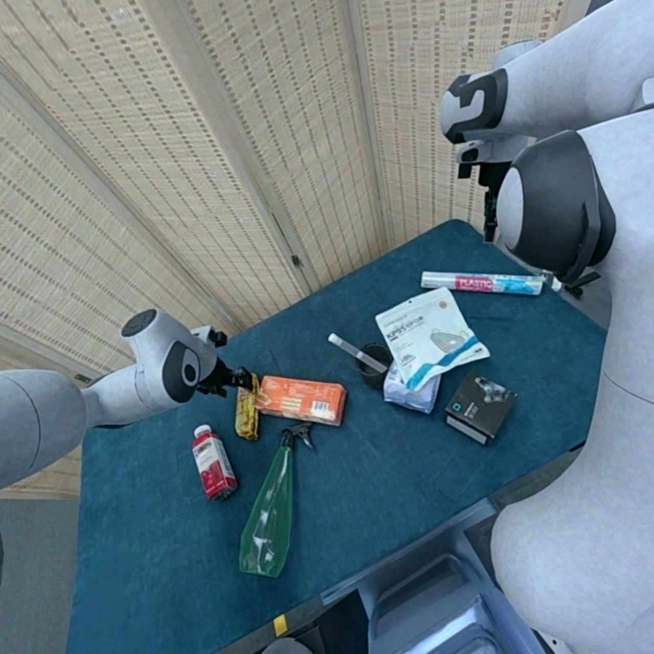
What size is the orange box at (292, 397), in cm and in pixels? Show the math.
Physical size ≈ 22.7 cm
Edge pixels: (258, 392), (343, 405)
Apparent size = √((343 − 258)² + (405 − 392)²) = 86 px
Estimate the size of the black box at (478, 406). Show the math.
Physical size ≈ 12.6 cm
Edge pixels: (463, 433), (492, 382)
Apparent size = √((492 − 463)² + (433 − 382)²) = 59 px
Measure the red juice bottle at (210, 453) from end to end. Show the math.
Physical size ≈ 17.4 cm
Edge pixels: (203, 430), (224, 498)
Apparent size = √((224 − 203)² + (498 − 430)²) = 71 px
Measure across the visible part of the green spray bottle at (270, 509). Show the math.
Physical size ≈ 8.3 cm
Edge pixels: (252, 508), (291, 512)
Apparent size = √((291 − 252)² + (512 − 508)²) = 39 px
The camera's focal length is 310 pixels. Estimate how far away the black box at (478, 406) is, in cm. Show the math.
Depth = focal length × physical size ÷ apparent size = 310 × 12.6 ÷ 59 = 66.2 cm
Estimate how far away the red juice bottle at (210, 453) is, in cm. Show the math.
Depth = focal length × physical size ÷ apparent size = 310 × 17.4 ÷ 71 = 76.0 cm
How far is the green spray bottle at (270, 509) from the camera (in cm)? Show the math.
Depth = focal length × physical size ÷ apparent size = 310 × 8.3 ÷ 39 = 66.0 cm
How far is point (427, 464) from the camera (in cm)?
67.1
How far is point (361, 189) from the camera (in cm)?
114.8
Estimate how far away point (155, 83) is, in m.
0.593
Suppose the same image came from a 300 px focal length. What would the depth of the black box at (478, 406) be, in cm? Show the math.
Depth = focal length × physical size ÷ apparent size = 300 × 12.6 ÷ 59 = 64.1 cm
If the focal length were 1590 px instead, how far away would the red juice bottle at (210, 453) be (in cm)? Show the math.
Depth = focal length × physical size ÷ apparent size = 1590 × 17.4 ÷ 71 = 389.7 cm
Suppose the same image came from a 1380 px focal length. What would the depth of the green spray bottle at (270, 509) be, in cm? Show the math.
Depth = focal length × physical size ÷ apparent size = 1380 × 8.3 ÷ 39 = 293.7 cm
